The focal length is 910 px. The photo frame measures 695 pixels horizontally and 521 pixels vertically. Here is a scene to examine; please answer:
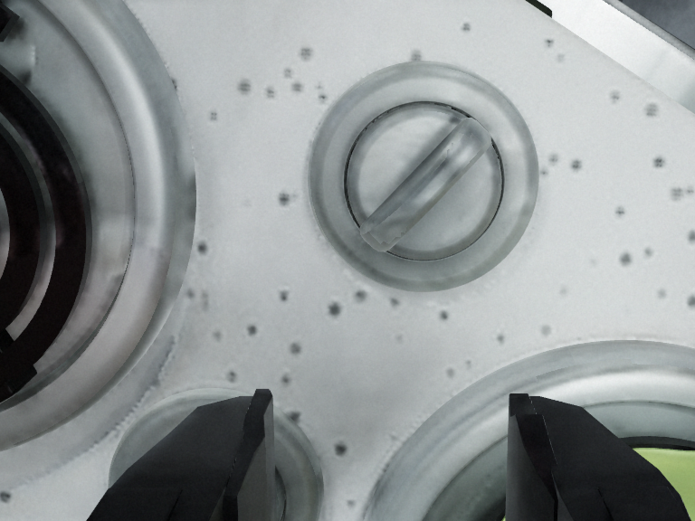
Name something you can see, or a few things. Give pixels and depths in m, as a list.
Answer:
- stove knob (451, 189): 0.206 m

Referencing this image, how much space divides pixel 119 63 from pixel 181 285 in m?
0.055

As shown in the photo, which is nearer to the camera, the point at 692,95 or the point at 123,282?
the point at 123,282

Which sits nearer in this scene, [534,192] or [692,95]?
[534,192]

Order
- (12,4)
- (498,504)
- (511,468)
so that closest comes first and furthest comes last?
1. (511,468)
2. (12,4)
3. (498,504)

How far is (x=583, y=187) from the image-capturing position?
0.216 meters

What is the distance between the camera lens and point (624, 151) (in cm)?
21.4

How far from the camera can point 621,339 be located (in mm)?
224

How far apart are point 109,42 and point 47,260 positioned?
0.055 meters

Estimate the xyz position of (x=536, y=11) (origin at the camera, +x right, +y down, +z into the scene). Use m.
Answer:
(0.043, -0.057, 0.208)

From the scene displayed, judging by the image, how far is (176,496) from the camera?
119 millimetres

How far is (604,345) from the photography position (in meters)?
0.221

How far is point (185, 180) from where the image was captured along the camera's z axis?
0.695 ft

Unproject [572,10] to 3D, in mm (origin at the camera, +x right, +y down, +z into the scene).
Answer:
(81, -91, 326)

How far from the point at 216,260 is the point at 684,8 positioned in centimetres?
61.7

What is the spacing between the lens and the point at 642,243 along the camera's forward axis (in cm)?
21.9

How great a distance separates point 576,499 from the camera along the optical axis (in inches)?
4.55

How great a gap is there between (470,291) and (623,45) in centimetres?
15.3
